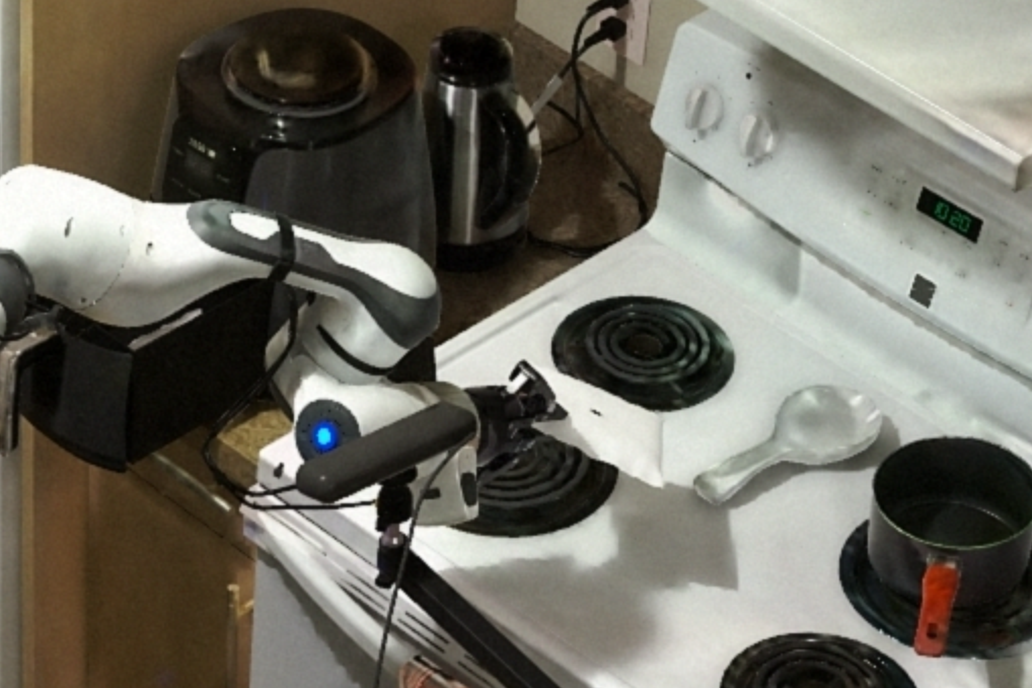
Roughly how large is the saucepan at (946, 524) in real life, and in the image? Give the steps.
True size ≈ 18.6 cm
Edges: (886, 583), (1017, 456)
Size in pixels = √((1017 − 886)² + (583 − 456)²) = 182 px
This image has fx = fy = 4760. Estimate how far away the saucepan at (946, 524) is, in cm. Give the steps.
Depth = focal length × true size ÷ size in pixels = 4760 × 18.6 ÷ 182 = 486.5 cm
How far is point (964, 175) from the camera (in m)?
4.686
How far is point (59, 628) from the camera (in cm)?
516.8
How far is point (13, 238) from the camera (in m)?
4.063
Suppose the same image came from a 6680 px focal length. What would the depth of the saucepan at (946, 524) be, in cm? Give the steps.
Depth = focal length × true size ÷ size in pixels = 6680 × 18.6 ÷ 182 = 682.7 cm
